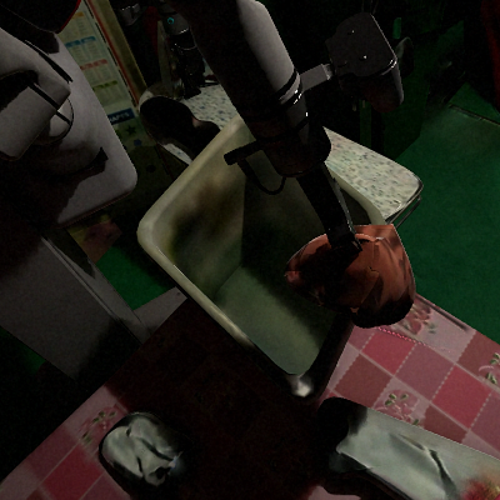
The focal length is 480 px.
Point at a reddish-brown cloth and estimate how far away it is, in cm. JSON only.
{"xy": [318, 273], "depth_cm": 57.1}
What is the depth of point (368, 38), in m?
0.378
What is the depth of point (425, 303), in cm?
91.1
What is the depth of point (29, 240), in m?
0.766
